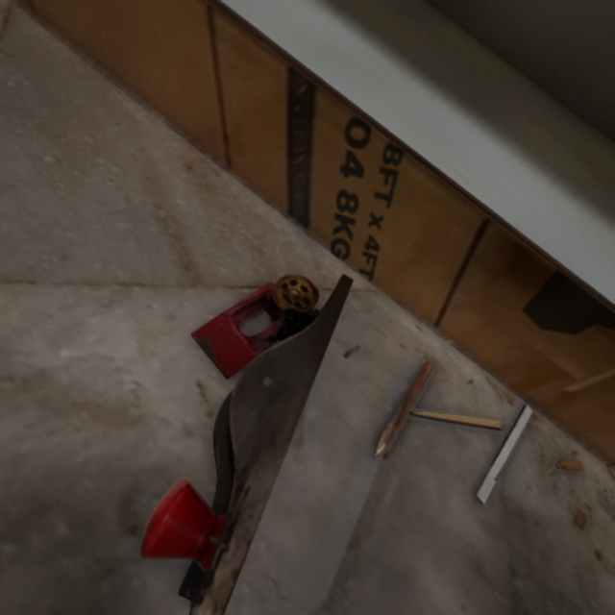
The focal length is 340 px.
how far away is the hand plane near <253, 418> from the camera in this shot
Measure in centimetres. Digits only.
15.1
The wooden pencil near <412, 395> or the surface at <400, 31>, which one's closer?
wooden pencil near <412, 395>
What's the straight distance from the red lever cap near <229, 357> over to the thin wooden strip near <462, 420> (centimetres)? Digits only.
18.2
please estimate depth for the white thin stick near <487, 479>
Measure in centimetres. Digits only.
23.7
